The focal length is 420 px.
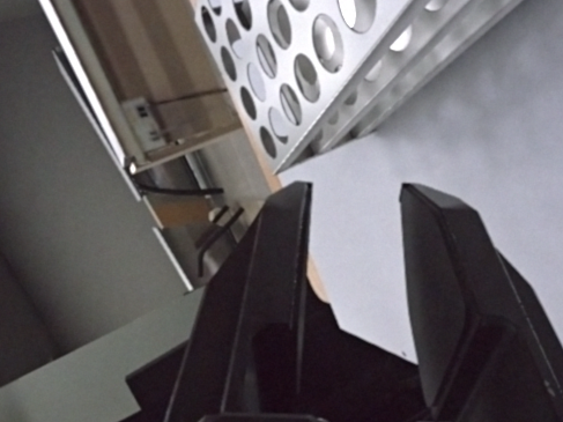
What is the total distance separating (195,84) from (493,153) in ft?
4.828

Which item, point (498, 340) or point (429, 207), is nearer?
point (498, 340)

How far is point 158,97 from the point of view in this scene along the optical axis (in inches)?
59.31

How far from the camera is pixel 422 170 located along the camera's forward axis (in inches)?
9.41

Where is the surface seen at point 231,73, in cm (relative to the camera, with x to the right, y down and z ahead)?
(-2.7, -7.9, 25.3)

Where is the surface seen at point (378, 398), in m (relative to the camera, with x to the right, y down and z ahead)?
(0.316, 0.607, 1.312)

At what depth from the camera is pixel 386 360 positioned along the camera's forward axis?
1392 millimetres

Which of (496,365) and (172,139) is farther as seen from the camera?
(172,139)

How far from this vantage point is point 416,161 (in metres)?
0.240

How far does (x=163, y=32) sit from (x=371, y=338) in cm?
140.6

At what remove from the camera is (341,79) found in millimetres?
142

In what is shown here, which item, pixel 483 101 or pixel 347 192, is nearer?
pixel 483 101

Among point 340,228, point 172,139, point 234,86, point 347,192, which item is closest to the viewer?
point 234,86

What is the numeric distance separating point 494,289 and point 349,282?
34.5cm

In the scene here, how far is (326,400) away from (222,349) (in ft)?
4.621

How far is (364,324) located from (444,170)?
0.226 meters

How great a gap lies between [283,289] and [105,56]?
5.187 ft

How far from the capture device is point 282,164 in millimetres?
226

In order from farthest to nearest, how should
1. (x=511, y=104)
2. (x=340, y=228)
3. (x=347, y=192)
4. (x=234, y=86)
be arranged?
(x=340, y=228), (x=347, y=192), (x=234, y=86), (x=511, y=104)

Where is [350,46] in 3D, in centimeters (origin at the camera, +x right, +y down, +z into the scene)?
(2.2, -5.0, 13.1)

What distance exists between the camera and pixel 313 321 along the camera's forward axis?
1369mm

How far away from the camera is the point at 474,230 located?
0.226ft

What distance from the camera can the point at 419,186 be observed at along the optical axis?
9.7 centimetres
